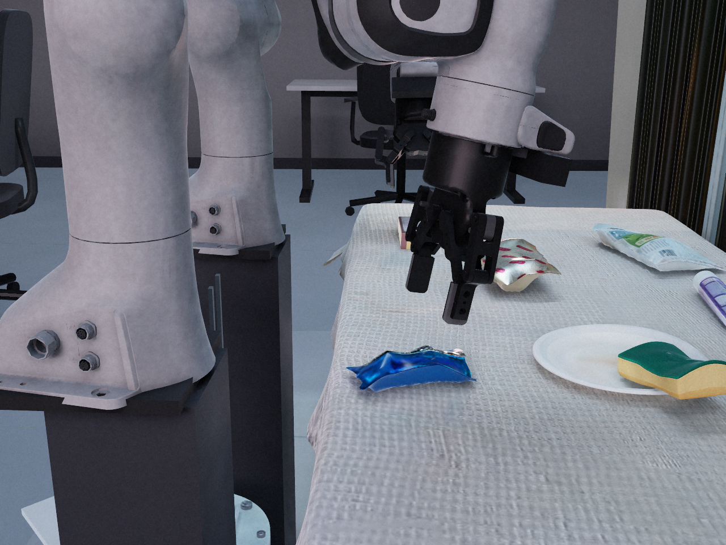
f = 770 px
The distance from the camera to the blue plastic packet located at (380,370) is 71.9 cm.
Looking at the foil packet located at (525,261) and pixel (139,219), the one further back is the foil packet located at (525,261).
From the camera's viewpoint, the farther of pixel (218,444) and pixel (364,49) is pixel (218,444).
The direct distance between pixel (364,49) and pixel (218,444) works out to 42.2 cm.
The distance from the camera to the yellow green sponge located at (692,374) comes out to 66.9 cm.
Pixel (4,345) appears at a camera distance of 71.5 cm.
